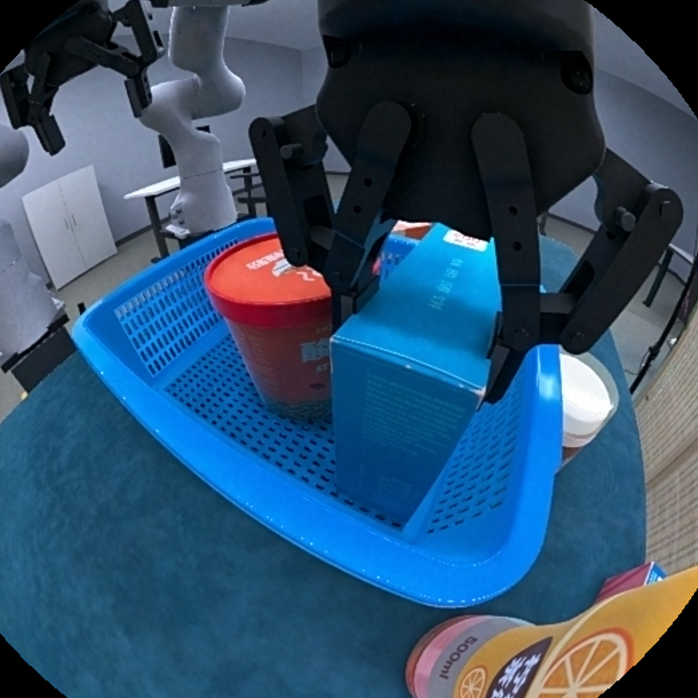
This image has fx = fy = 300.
[request] Give the depth of the blue basket at (491, 550) relative to the camera. (in m) Round it. Answer in a sentence.
[reply] The camera is separated from the blue basket at (491, 550) by 0.08 m.
[request] Estimate, in the real 3D scene, the distance from point (303, 178) to point (251, 509). (in m) Round it. Answer in a sentence.
[reply] The distance of point (303, 178) from point (251, 509) is about 0.12 m.
[request] Depth of the blue box at (419, 393) from the viewer in m? Round it. Answer in a sentence.
[reply] In camera coordinates, the blue box at (419, 393) has a depth of 0.10 m.
[request] Let me know the depth of the black stand at (662, 338). (in m) Round it. Answer in a sentence.
[reply] Measured from the camera, the black stand at (662, 338) is 0.53 m away.
[request] depth of point (186, 220) relative to point (224, 75), how much more
(in m) Round it. Answer in a sentence.
[reply] The additional distance from the camera to point (186, 220), beyond point (224, 75), is 0.19 m.
